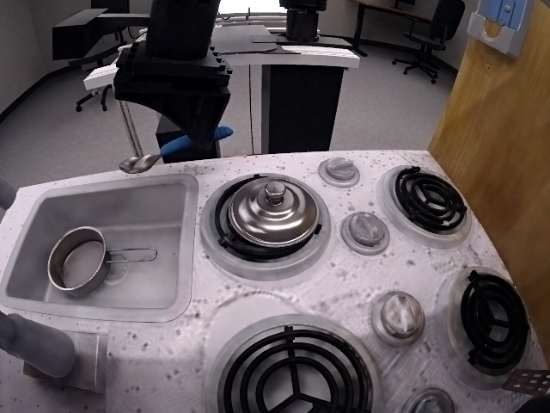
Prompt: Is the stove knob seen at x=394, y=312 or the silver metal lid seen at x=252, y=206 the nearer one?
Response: The stove knob

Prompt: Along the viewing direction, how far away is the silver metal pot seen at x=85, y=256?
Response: 29.6 cm

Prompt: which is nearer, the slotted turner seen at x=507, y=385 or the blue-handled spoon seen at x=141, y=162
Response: The slotted turner

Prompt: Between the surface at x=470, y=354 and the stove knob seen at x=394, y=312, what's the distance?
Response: 8.8 cm

